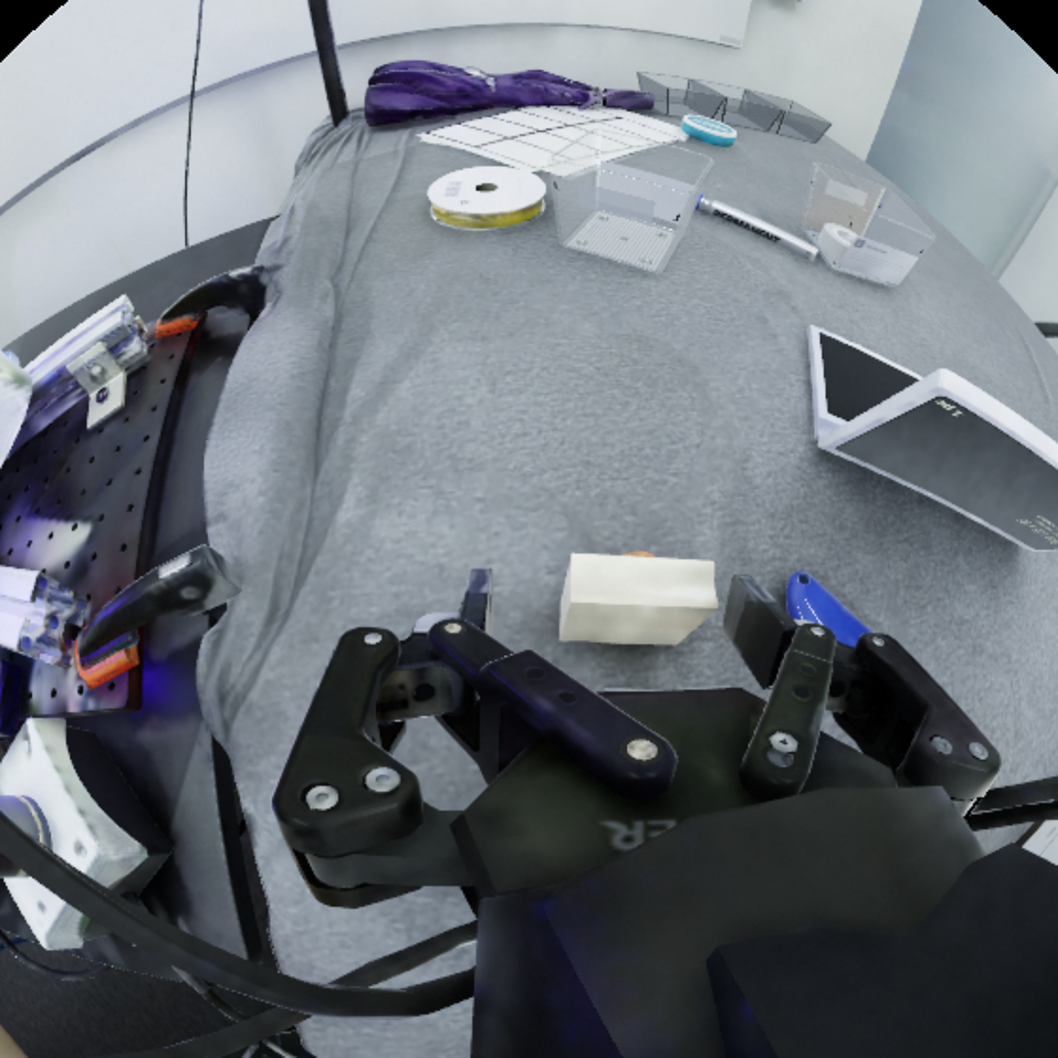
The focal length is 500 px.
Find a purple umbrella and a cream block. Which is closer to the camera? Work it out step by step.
Purple umbrella: pixel (443, 91), depth ≈ 43.1 cm
Cream block: pixel (641, 599), depth ≈ 16.2 cm
Depths: 16.2 < 43.1
Closer: cream block
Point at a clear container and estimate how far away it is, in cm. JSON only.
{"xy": [618, 184], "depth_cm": 25.0}
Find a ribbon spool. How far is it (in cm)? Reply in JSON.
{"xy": [461, 197], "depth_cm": 33.1}
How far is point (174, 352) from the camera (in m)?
0.272
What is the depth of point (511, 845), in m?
0.063
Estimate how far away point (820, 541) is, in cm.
23.0
